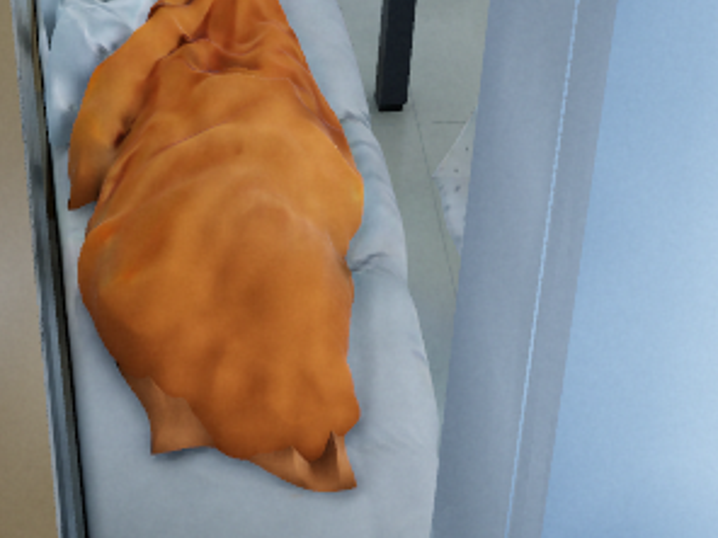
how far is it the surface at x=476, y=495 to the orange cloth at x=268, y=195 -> about 0.83 meters
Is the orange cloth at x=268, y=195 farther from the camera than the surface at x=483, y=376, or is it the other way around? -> the orange cloth at x=268, y=195
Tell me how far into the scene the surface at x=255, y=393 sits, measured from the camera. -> about 3.97 meters
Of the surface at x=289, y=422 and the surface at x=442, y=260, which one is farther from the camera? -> the surface at x=442, y=260
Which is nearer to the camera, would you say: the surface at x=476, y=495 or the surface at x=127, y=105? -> the surface at x=476, y=495
